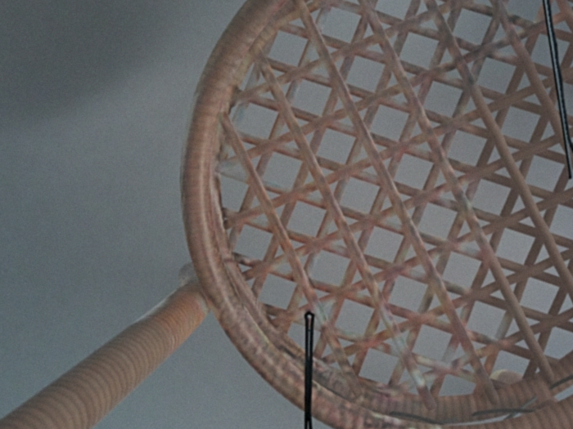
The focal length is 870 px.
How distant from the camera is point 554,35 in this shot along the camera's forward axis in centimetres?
19.5

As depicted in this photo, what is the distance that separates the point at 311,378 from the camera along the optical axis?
0.661ft

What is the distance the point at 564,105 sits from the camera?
0.196 m

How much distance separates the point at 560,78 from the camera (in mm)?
196

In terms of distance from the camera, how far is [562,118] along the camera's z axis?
0.643 feet

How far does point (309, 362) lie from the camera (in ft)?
0.661

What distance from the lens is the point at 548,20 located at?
0.195 meters

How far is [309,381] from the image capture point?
7.94 inches

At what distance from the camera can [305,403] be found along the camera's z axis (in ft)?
0.662
